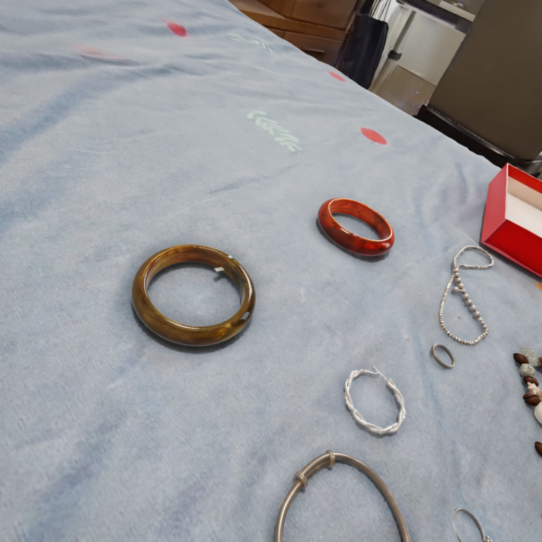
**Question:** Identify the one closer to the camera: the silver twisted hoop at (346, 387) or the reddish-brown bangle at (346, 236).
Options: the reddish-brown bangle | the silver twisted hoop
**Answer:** the silver twisted hoop

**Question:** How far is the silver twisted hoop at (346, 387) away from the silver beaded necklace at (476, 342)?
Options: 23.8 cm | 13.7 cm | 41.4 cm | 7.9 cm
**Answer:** 13.7 cm

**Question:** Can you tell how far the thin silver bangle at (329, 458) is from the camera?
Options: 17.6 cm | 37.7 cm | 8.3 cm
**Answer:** 17.6 cm

